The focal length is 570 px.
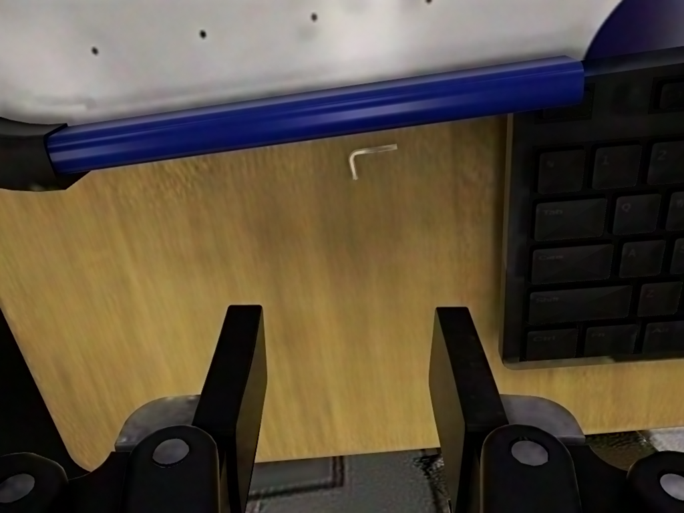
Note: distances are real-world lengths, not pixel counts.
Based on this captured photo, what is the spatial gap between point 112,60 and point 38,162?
29mm

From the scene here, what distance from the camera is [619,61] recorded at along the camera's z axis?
0.133 m

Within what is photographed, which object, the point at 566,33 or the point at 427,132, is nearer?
the point at 566,33

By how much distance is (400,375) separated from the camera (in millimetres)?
279

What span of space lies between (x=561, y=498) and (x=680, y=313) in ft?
0.632

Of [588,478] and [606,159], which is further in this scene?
[606,159]

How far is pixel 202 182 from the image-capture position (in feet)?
0.776

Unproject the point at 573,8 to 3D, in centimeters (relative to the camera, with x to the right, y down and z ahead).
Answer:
(5.1, -5.4, 12.5)

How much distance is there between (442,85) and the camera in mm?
121

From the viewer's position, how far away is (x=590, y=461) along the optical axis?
0.084 metres

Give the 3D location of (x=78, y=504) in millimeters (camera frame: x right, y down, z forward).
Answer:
(-36, 34, 77)

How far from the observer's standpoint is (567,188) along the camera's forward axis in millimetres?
202

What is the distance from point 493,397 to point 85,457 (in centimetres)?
28.3

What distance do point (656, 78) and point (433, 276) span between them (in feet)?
0.375

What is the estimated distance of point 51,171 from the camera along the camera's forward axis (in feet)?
0.424

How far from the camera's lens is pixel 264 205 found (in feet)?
0.790

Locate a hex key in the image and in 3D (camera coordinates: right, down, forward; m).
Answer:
(379, 147), at (0.015, -0.043, 0.227)

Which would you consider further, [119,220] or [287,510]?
[287,510]
